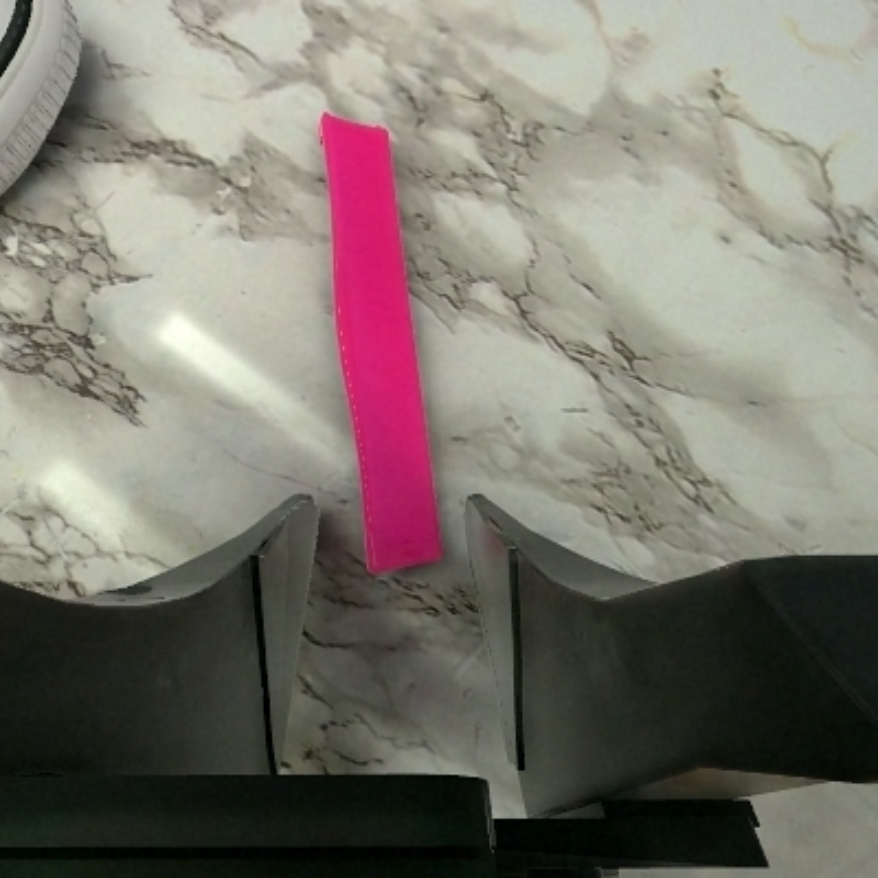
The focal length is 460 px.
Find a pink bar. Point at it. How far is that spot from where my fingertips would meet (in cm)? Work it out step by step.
Where the fingertips would meet: pixel (384, 496), depth ≈ 14.0 cm
Pink bar: pixel (356, 257), depth ≈ 15.7 cm
Forward = object depth − fingertip depth = 15.7 − 14.0 = 1.7 cm
Right of the fingertips ≈ -1.0 cm
Down from the fingertips ≈ -8.0 cm
Straight-line distance = √(forward² + right² + down²) = √(1.7² + (-1.0)² + (-8.0)²) = 8.2 cm
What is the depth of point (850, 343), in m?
0.165
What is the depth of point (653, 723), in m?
0.048
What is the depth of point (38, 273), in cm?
17.9
